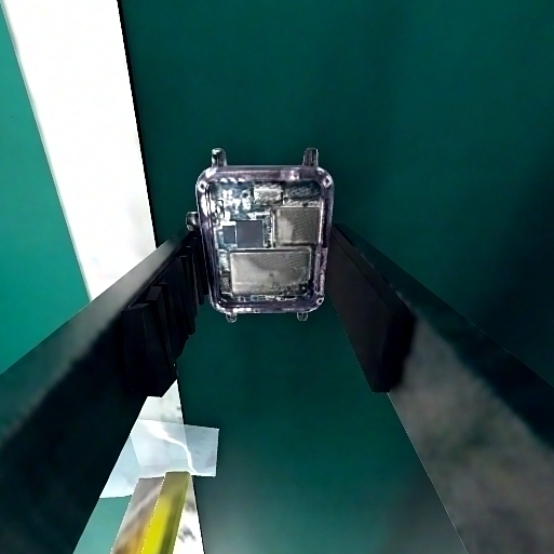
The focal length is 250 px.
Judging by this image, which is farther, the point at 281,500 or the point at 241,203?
the point at 281,500

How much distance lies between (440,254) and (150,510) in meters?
0.23

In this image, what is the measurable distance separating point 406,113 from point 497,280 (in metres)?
0.10

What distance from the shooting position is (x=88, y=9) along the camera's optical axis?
0.07 metres

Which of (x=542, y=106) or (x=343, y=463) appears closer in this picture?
(x=542, y=106)

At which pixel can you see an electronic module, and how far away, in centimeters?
(282, 229), 7.4 centimeters

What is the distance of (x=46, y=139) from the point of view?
88mm

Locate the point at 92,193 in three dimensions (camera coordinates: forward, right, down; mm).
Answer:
(99, -77, -35)

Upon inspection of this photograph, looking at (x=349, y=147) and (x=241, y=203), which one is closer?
(x=241, y=203)

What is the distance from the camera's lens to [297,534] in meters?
0.26

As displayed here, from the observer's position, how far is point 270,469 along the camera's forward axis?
0.20 metres

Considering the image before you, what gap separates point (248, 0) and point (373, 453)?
26.6 centimetres

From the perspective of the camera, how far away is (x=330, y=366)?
0.511 ft

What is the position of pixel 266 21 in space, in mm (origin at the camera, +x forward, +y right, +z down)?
(77, -4, -88)

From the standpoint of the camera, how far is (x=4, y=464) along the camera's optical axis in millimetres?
22

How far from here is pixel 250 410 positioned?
17.2 cm

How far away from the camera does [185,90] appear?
8.6 cm

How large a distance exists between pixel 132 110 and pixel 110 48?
0.061 ft
